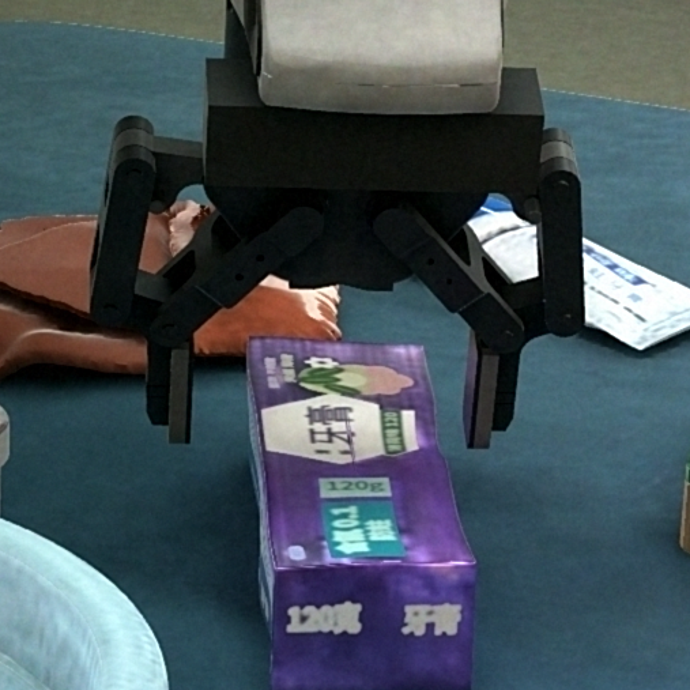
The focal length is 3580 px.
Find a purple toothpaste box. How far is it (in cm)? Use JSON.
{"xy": [365, 445], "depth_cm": 106.5}
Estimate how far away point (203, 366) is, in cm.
124.1
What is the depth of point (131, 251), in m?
1.050
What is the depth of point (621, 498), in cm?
114.3
